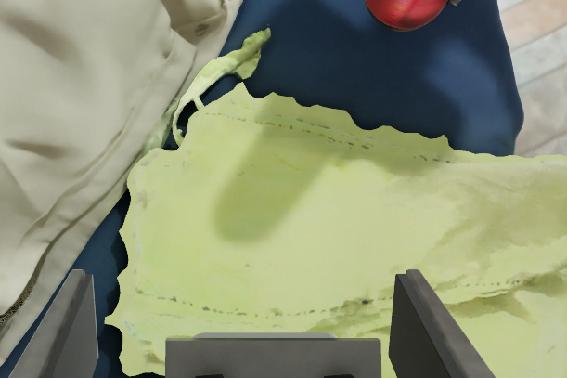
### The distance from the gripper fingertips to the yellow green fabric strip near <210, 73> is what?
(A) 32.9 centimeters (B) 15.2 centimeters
(A) 32.9 centimeters

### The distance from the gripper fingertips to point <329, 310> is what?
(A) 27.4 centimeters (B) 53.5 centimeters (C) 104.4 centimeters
(A) 27.4 centimeters

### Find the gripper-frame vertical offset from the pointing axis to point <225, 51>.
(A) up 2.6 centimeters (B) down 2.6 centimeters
(A) up 2.6 centimeters

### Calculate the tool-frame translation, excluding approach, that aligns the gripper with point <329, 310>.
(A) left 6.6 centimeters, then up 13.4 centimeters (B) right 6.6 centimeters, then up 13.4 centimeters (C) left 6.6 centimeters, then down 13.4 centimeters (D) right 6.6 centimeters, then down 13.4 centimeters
(D) right 6.6 centimeters, then down 13.4 centimeters

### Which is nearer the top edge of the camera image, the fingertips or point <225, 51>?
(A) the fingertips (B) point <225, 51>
(B) point <225, 51>

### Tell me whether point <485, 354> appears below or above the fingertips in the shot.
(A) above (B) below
(B) below

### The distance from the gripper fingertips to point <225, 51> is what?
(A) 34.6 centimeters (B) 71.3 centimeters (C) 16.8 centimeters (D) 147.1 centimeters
(A) 34.6 centimeters

